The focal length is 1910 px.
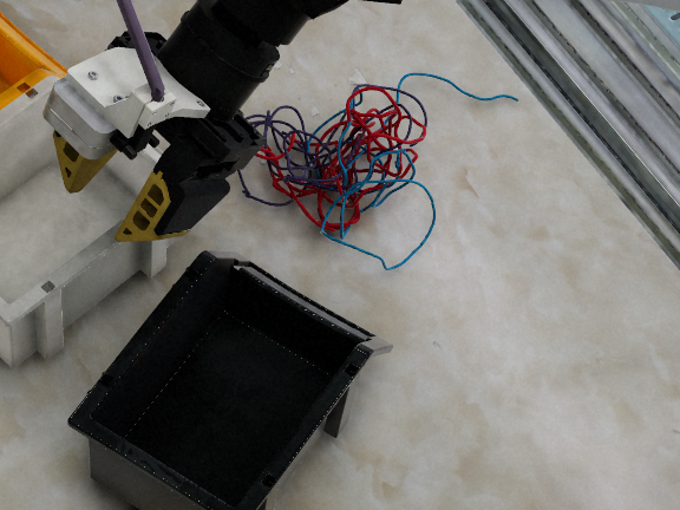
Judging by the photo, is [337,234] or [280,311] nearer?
[280,311]

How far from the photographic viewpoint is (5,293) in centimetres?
121.6

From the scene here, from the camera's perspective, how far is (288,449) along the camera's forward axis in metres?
1.09

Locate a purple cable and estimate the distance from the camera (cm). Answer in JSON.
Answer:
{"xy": [302, 168], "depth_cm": 125.8}

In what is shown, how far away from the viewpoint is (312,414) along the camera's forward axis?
1108mm

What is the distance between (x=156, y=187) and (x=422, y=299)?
23.7 cm

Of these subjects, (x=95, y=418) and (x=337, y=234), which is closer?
(x=95, y=418)

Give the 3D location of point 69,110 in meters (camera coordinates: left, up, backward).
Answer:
(0.144, 0.077, -1.016)

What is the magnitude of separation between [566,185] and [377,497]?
0.28 meters

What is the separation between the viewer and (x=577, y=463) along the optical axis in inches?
47.22

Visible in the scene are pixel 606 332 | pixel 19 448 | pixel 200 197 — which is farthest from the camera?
pixel 606 332

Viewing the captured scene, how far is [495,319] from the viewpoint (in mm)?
1249

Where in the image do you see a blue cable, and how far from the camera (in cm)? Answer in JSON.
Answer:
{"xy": [373, 204], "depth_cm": 126.2}

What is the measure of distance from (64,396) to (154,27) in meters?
0.30

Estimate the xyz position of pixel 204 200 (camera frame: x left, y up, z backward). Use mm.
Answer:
(78, 32, -1100)

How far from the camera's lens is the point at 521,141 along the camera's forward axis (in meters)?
1.33

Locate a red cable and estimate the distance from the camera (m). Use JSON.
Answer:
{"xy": [381, 133], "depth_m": 1.232}

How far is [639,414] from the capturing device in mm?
1223

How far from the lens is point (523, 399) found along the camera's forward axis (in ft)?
4.00

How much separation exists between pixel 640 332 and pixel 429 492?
0.19m

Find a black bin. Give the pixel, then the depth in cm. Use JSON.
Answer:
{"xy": [226, 431], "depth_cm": 118.1}
